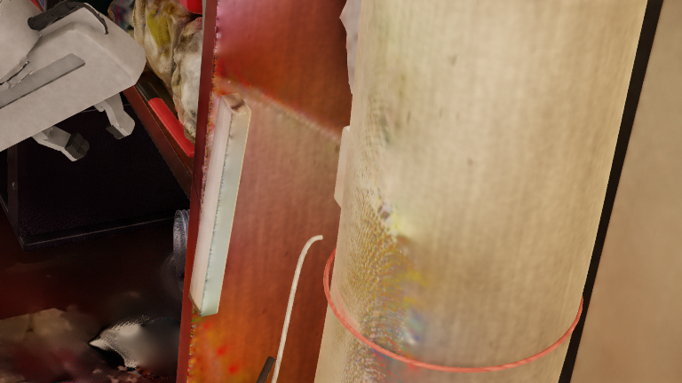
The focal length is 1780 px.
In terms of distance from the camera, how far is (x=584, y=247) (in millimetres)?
1412

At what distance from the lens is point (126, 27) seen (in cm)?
181.8

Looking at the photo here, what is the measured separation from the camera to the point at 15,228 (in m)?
2.003

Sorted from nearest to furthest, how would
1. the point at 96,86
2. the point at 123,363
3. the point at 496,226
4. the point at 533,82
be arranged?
the point at 533,82 < the point at 496,226 < the point at 96,86 < the point at 123,363

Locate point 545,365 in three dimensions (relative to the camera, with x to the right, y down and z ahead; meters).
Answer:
(0.169, 0.144, 1.475)

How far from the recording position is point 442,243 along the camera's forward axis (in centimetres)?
135.6

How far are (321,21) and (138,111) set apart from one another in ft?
0.900

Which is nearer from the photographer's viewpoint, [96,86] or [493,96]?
[493,96]

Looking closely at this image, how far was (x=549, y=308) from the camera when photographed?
1421mm

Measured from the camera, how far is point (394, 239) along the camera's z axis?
4.521 ft

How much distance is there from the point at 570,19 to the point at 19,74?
520mm

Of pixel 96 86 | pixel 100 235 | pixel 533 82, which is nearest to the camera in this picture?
pixel 533 82

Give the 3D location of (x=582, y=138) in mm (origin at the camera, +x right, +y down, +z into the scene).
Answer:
(177, -39, 1311)

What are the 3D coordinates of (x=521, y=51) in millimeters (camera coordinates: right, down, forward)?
(125, -97, 1237)

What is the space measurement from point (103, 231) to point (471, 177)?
0.809m

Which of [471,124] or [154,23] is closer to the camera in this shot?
[471,124]

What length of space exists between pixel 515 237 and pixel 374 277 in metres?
0.130

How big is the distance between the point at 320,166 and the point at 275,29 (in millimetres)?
169

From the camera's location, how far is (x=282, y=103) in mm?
1591

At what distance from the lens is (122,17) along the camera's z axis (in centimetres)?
182.8

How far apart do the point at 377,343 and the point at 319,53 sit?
11.04 inches

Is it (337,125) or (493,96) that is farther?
(337,125)

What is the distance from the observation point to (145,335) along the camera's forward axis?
1911 mm
